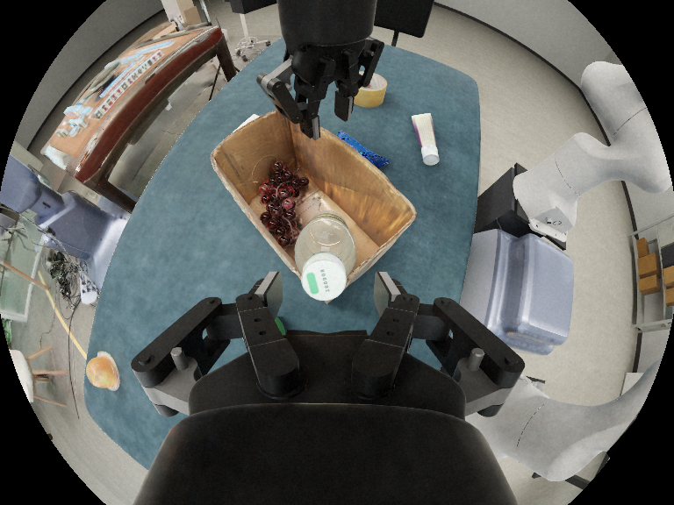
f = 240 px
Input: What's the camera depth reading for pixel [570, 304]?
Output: 13.6 inches
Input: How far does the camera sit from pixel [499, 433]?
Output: 8.7 inches
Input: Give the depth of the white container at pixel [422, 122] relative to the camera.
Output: 17.8 inches
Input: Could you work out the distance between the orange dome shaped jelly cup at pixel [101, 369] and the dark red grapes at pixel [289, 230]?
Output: 19.8 inches
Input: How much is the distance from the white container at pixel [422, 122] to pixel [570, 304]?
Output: 21.7 inches
